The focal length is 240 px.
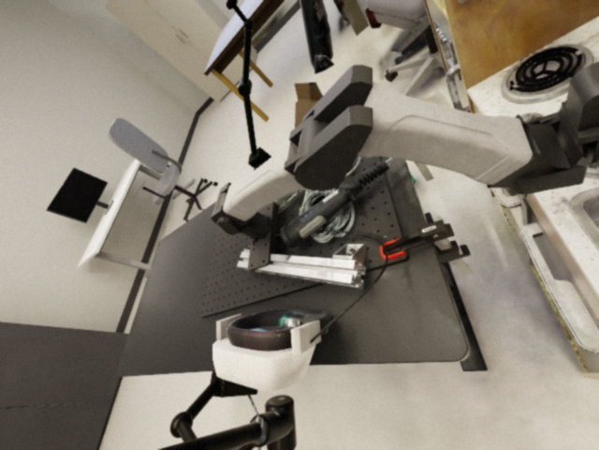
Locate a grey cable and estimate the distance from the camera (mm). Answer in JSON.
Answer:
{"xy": [342, 222], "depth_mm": 479}

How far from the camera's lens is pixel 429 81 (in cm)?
143.1

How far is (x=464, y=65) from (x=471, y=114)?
1.377ft

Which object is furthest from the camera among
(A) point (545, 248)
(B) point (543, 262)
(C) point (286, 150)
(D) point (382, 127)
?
(A) point (545, 248)

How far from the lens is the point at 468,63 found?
1.805 feet

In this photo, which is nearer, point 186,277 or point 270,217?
point 270,217

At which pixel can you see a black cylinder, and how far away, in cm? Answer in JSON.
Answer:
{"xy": [313, 221], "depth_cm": 48.0}

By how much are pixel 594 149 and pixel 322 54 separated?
65.44 inches

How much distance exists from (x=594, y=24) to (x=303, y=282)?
766 mm

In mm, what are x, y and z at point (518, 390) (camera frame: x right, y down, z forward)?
(659, 496, 727)

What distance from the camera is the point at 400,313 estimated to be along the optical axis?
0.365 metres

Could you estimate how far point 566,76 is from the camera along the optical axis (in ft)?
1.489

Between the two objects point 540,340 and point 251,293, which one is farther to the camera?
point 540,340

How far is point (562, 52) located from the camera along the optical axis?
1.555 feet

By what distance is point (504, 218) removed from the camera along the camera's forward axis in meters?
0.920

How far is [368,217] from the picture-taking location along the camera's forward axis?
45.6 cm

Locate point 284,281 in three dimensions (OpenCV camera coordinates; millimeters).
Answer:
(-32, 125, 532)

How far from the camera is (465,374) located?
818 millimetres

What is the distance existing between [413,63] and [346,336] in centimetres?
163.7
